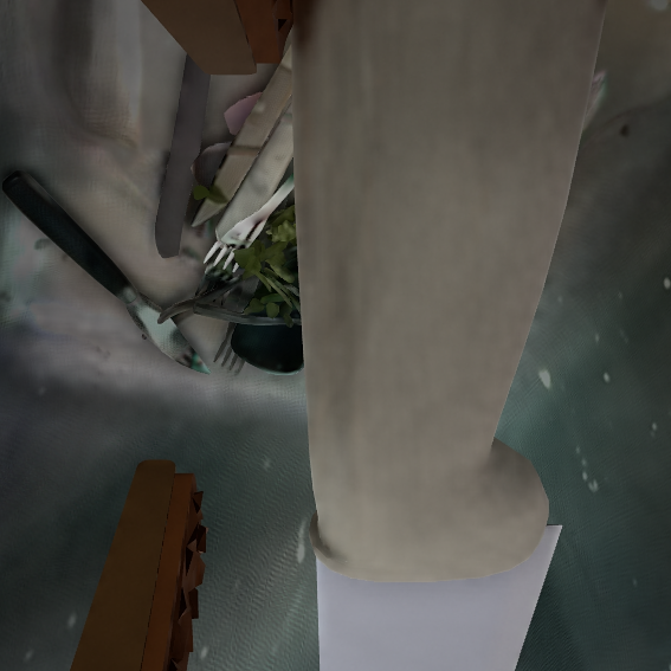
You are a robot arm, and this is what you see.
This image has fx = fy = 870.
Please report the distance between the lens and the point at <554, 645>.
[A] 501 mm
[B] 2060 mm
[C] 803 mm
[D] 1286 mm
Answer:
A
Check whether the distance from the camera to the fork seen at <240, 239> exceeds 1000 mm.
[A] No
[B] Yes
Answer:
A
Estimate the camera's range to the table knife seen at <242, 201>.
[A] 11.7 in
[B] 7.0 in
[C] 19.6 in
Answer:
C
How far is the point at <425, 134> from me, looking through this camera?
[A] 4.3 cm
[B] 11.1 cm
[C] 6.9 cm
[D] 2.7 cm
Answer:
C
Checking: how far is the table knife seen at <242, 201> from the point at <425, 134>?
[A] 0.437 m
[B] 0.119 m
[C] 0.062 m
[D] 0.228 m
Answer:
A
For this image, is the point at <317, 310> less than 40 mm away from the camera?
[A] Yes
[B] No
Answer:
B
